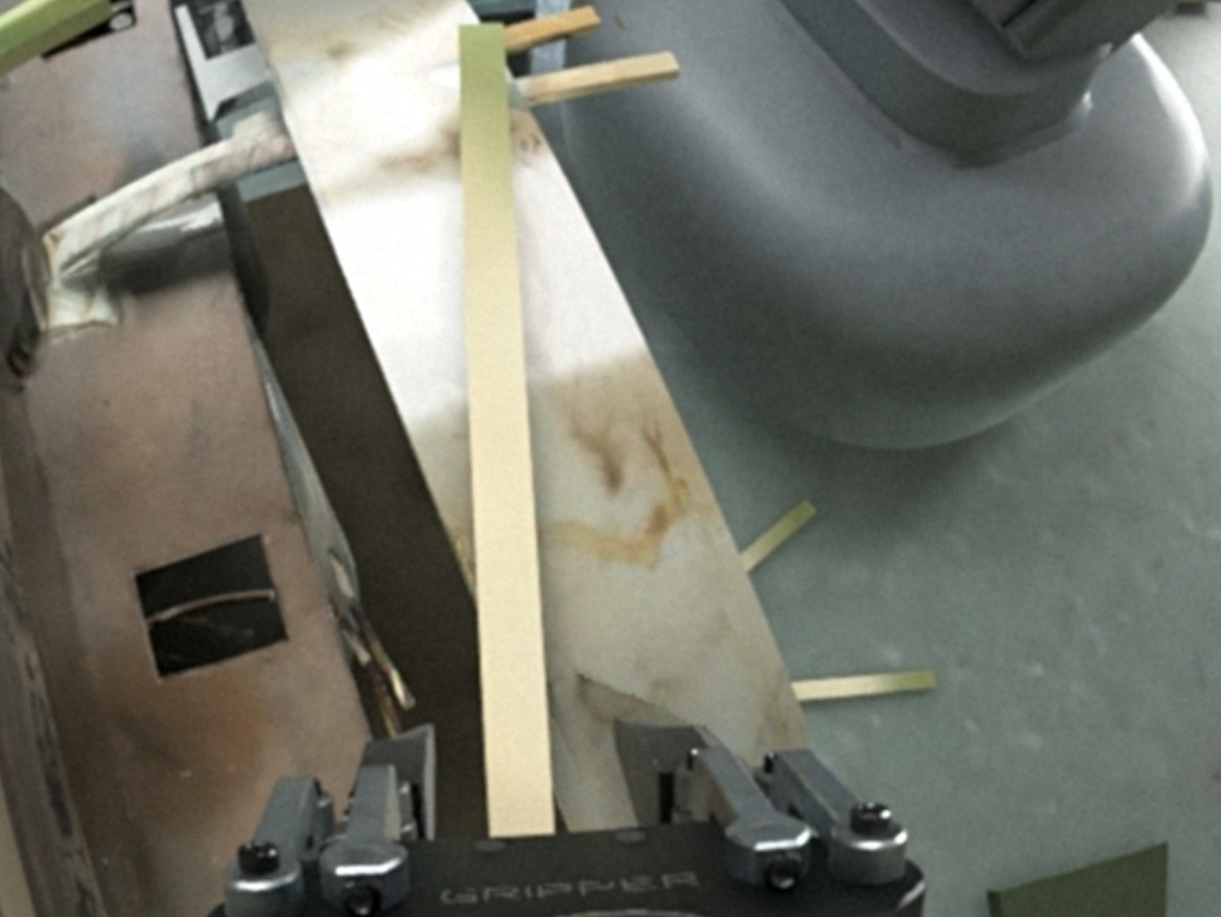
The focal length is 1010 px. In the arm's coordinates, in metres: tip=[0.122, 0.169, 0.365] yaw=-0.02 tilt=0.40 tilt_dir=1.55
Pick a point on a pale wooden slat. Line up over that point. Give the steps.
Pale wooden slat: at (502, 500)
Going straight down, the gripper lands at: (496, 801)
Offset right in the picture ≈ -0.002 m
Offset up in the picture ≈ 0.056 m
Picture right, in the arm's axes = (cos(yaw), sin(yaw)) = (cos(-0.02), sin(-0.02)) = (1.000, -0.020)
Picture up, in the arm's axes = (-sin(yaw), cos(yaw)) = (0.020, 1.000)
Move = offset right × picture right + offset up × picture up = -0.002 × (1.000, -0.020) + 0.056 × (0.020, 1.000) = (-0.001, 0.056) m
New position = tip + move = (0.122, 0.169) + (-0.001, 0.056) = (0.121, 0.225) m
Distance to move = √((-0.001)² + 0.056²) = 0.056 m
Lined up to begin with (within 0.02 m)? 0.056 ≥ 0.02, so no
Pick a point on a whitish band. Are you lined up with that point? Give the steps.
Whitish band: at (75, 250)
Going straight down, the gripper lands at: (496, 801)
Offset right in the picture ≈ -0.137 m
Offset up in the picture ≈ 0.161 m
Picture right, in the arm's axes = (cos(yaw), sin(yaw)) = (cos(-0.02), sin(-0.02)) = (1.000, -0.020)
Picture up, in the arm's axes = (-sin(yaw), cos(yaw)) = (0.020, 1.000)
Move = offset right × picture right + offset up × picture up = -0.137 × (1.000, -0.020) + 0.161 × (0.020, 1.000) = (-0.134, 0.164) m
New position = tip + move = (0.122, 0.169) + (-0.134, 0.164) = (-0.012, 0.333) m
Distance to move = √((-0.134)² + 0.164²) = 0.212 m
Lined up (within 0.02 m)? 0.212 ≥ 0.02, so no
